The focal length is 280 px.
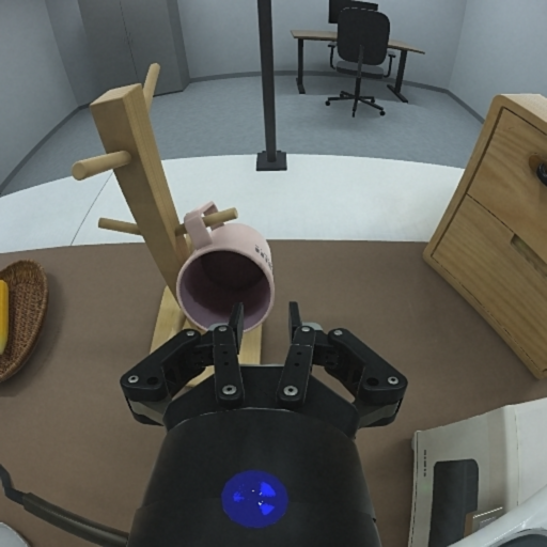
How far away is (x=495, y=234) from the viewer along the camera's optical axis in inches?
12.71

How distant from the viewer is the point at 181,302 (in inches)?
8.82

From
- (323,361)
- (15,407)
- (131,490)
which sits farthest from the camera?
(15,407)

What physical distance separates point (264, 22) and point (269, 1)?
0.151 feet

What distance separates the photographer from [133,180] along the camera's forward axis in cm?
16.5

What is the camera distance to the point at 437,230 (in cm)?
42.0

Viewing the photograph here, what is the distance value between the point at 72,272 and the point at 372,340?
0.566m

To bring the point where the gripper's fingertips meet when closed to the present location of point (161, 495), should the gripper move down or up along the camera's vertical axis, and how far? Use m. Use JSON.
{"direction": "down", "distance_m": 0.026}

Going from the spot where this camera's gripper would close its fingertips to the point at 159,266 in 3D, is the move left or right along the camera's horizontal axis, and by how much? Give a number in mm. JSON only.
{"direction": "left", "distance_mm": 99}

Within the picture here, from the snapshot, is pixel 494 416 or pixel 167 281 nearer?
pixel 494 416

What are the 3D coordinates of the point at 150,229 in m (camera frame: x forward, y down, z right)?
(0.205, -0.035, -0.096)

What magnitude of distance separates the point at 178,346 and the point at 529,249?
445mm

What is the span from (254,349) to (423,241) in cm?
38.7

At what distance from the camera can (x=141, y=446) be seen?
0.304 m

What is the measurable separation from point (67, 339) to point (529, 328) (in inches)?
30.33

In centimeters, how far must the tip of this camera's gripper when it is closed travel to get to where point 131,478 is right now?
31.3

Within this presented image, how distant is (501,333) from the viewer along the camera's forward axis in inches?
14.73

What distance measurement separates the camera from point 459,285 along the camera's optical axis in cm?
42.6

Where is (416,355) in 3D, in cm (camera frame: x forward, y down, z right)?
(37.8, 12.3, 21.5)

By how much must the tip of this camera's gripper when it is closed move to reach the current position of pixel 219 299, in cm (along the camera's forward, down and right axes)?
(7.7, -0.3, -5.0)

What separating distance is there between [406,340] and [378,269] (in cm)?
13.5

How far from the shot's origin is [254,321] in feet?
0.787

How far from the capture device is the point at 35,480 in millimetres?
242

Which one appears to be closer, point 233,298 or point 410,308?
point 233,298

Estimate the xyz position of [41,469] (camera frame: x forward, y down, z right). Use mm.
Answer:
(255, 304, -360)

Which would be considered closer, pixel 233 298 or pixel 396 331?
pixel 233 298

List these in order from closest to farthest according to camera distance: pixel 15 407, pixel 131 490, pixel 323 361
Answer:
pixel 323 361, pixel 131 490, pixel 15 407
